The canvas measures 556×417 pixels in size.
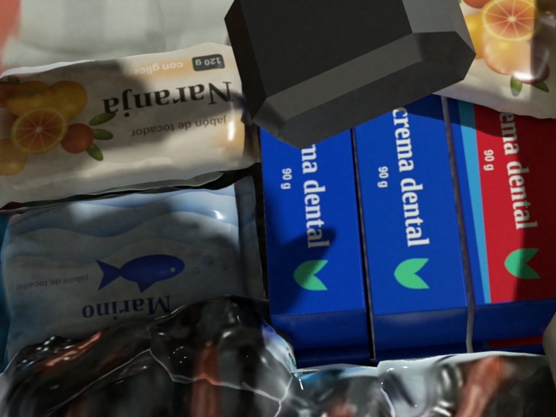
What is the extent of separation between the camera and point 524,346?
23.74 inches

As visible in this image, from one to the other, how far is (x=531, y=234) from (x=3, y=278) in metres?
0.208

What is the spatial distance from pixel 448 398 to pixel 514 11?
0.149 m

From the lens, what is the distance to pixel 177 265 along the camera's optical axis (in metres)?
0.621

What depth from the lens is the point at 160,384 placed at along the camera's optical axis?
57.8 cm

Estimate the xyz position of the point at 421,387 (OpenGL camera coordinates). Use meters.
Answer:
(0.053, -0.066, -0.585)

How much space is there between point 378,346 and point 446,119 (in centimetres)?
9.6

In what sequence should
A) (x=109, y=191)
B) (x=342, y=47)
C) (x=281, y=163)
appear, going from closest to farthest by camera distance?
(x=342, y=47), (x=281, y=163), (x=109, y=191)

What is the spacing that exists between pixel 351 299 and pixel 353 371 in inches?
1.06

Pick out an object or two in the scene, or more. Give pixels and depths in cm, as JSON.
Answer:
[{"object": "toothpaste box", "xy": [426, 290], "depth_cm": 58.1}]

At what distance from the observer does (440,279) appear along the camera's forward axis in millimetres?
582

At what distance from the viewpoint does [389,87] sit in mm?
428

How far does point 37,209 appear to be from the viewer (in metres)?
0.667

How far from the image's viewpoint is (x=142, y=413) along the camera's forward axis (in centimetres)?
57.2

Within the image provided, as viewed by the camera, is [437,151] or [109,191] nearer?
[437,151]

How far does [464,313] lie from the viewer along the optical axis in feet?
1.907

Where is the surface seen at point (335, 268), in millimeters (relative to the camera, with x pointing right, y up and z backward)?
(21, -22, -588)

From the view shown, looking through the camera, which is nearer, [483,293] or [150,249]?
[483,293]
